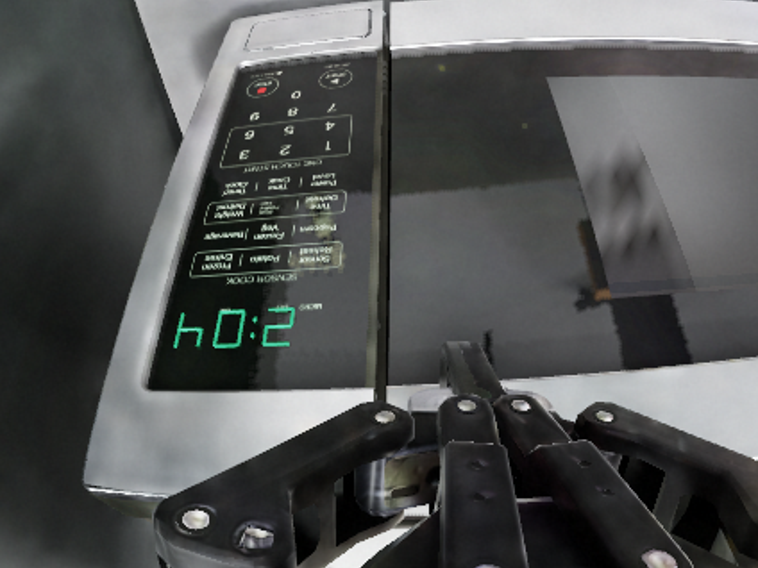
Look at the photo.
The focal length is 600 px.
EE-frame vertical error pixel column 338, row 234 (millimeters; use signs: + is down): -27
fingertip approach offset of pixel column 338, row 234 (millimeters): 62
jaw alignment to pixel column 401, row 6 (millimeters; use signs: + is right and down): [-3, -137]
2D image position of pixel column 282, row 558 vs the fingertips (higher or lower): lower
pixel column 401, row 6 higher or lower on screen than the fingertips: higher
